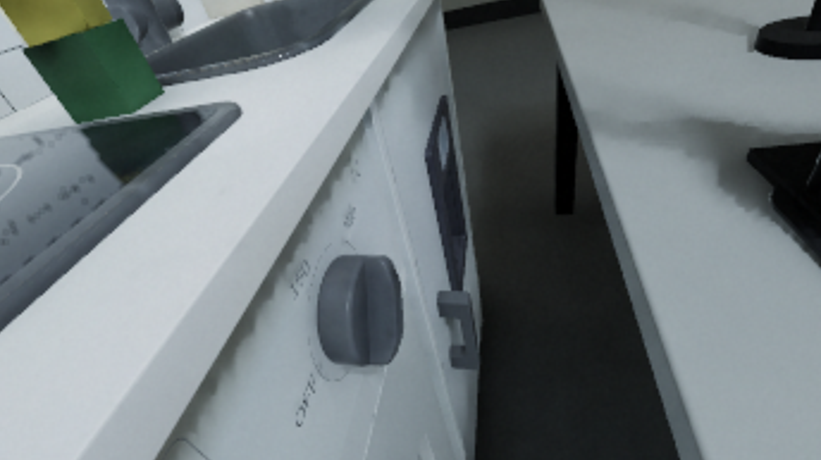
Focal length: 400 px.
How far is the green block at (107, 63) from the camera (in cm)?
18.9
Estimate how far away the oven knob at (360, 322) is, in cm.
13.3
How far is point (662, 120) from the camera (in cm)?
28.8
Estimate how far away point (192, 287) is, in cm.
7.6
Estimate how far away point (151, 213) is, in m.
0.104
